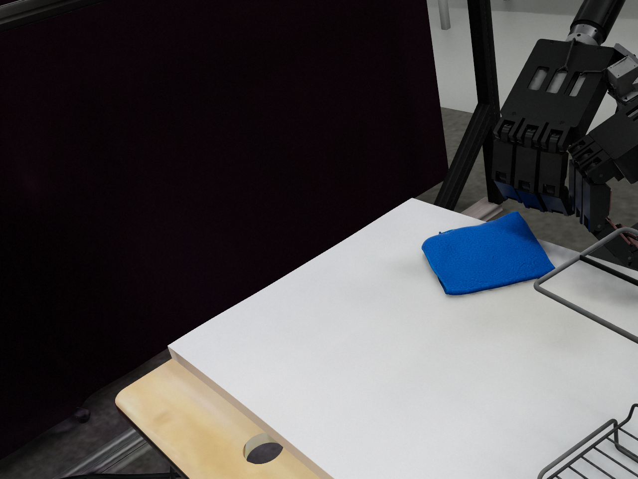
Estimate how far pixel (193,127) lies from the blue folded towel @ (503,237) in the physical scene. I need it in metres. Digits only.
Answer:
1.12
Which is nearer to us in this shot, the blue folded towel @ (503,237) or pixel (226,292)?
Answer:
blue folded towel @ (503,237)
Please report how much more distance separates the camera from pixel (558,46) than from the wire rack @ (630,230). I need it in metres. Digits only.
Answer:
0.40
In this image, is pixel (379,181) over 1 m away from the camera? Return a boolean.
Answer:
true
